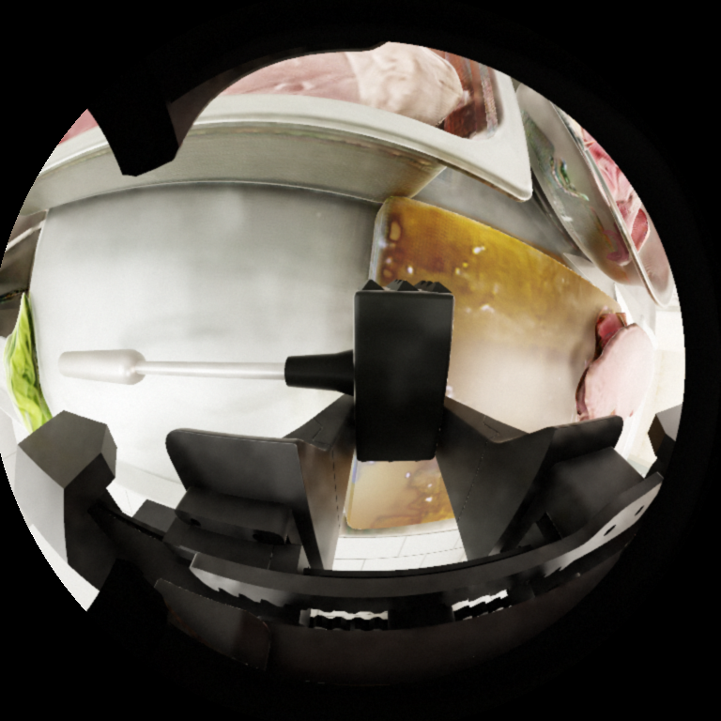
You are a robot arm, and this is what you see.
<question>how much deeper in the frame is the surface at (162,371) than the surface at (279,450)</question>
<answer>Around 56 mm</answer>
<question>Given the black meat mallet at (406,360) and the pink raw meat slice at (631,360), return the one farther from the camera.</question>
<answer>The pink raw meat slice</answer>
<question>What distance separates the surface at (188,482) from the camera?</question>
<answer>Around 41 mm</answer>
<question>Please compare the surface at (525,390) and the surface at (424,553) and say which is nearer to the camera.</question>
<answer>The surface at (525,390)</answer>
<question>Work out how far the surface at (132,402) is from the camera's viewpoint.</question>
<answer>Around 147 mm</answer>
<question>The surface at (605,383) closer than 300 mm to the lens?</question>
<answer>Yes</answer>
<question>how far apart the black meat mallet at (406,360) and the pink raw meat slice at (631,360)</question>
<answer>Around 291 mm</answer>
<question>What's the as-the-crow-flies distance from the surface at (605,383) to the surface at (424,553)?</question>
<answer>Around 1725 mm</answer>
